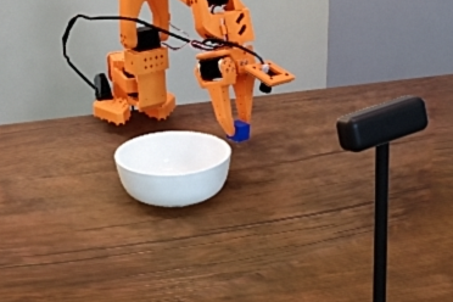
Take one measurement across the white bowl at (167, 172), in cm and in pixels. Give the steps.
Physical size: about 12.8 cm
Edge pixels: (117, 169), (228, 169)
Size in pixels = 228 - 117 = 111 px
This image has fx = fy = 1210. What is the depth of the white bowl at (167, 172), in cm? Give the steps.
Depth = focal length * physical size / size in pixels = 1210 * 12.8 / 111 = 139.5 cm
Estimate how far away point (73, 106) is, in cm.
223.3
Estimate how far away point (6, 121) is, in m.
2.201
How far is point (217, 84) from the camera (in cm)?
140.1
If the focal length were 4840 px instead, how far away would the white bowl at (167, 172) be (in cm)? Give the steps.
Depth = focal length * physical size / size in pixels = 4840 * 12.8 / 111 = 558.1 cm
